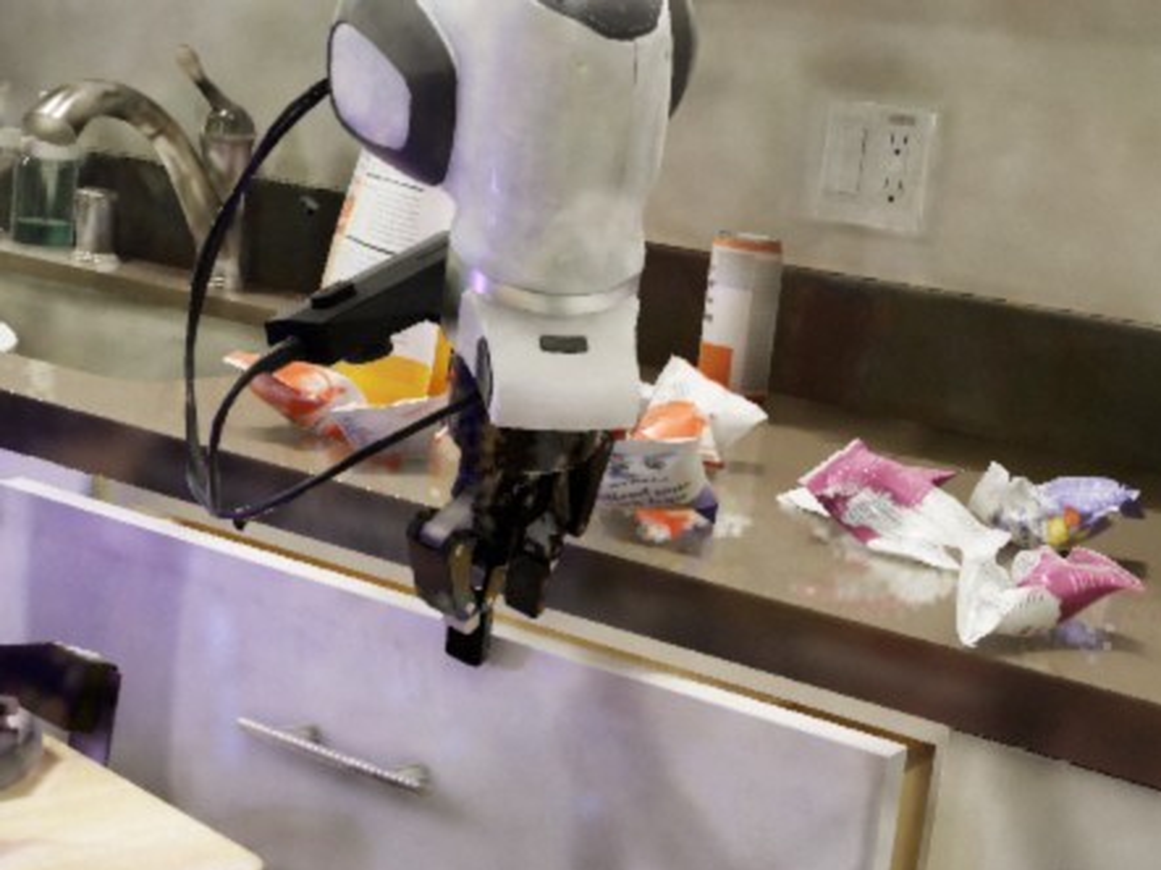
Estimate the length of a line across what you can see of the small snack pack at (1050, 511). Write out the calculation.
True size ≈ 9.0 cm
Opposite edges: (970, 499), (1117, 521)
Size in pixels = sqrt((1117 - 970)^2 + (521 - 499)^2) = 149 px
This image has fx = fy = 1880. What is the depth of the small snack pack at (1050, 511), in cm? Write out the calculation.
Depth = focal length * true size / size in pixels = 1880 * 9.0 / 149 = 113.6 cm
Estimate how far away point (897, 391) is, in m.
1.578
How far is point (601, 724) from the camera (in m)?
0.935
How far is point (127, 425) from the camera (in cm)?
118.3
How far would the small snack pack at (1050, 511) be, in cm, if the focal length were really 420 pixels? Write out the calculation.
Depth = focal length * true size / size in pixels = 420 * 9.0 / 149 = 25.4 cm
